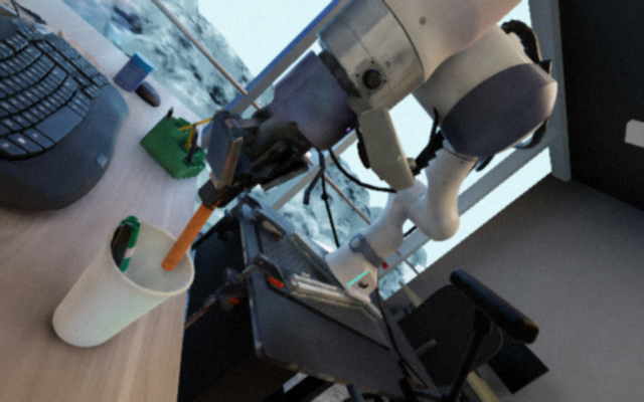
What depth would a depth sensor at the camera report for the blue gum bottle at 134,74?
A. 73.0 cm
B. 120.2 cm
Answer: A
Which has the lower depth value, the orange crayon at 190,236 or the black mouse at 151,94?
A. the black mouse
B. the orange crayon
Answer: B
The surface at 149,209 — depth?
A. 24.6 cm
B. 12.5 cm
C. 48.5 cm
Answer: C
